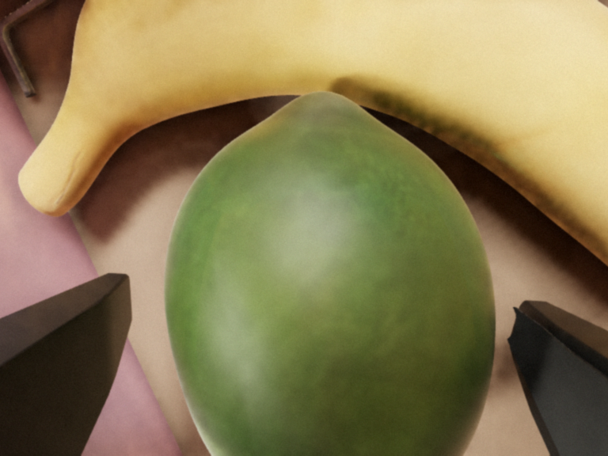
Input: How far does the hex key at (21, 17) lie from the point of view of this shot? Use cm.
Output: 12.9 cm or so.
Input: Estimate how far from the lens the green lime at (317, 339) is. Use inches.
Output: About 2.9 in from the camera.
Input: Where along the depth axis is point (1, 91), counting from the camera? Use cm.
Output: Roughly 13.2 cm from the viewpoint.
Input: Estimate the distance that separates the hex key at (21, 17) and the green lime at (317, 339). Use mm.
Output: Roughly 110 mm.
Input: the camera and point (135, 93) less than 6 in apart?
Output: Yes.
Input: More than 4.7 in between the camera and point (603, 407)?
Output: No.
